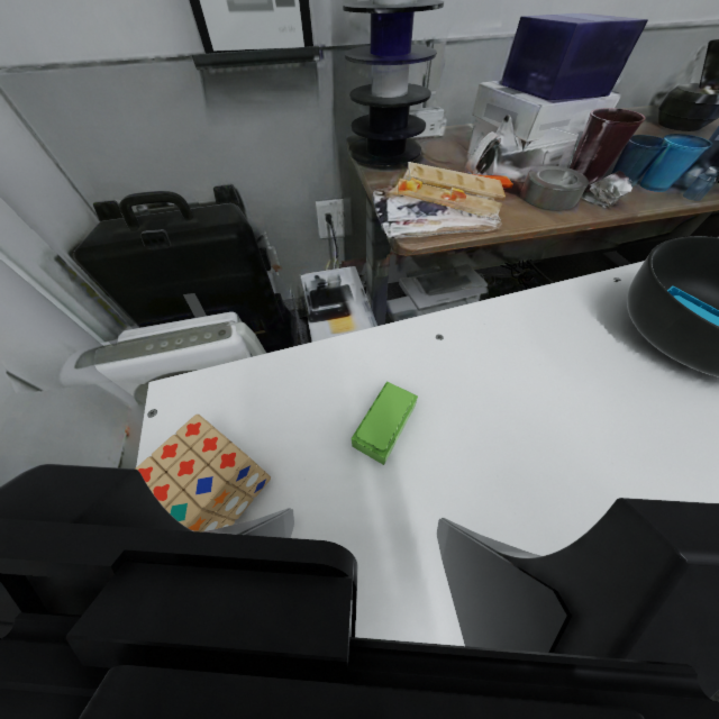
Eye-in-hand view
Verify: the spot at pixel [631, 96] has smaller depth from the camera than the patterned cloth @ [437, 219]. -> nope
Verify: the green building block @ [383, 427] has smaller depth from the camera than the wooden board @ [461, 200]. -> yep
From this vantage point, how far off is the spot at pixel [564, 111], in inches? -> 23.7
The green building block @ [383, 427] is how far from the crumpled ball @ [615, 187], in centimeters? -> 73.6
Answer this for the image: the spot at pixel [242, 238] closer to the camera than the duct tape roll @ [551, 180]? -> nope
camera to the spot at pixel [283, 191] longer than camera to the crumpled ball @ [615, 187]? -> yep
